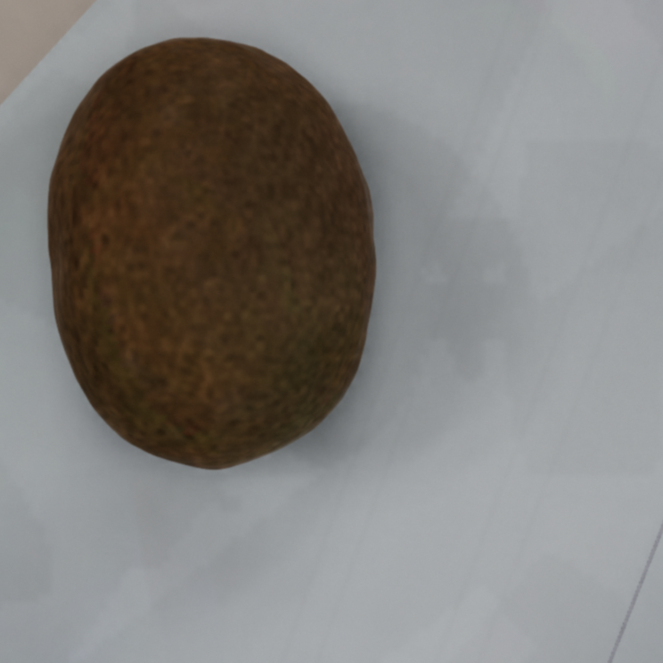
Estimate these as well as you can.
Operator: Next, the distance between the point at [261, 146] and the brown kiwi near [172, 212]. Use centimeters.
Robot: 1.7 centimeters
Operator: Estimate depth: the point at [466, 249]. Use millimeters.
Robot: 195 millimeters
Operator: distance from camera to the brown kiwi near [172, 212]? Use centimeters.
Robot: 14.4 centimeters
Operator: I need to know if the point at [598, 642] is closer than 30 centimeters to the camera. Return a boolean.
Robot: true
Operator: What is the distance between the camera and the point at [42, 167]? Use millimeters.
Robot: 198 millimeters
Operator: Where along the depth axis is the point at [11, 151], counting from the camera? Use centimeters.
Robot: 19.8 centimeters
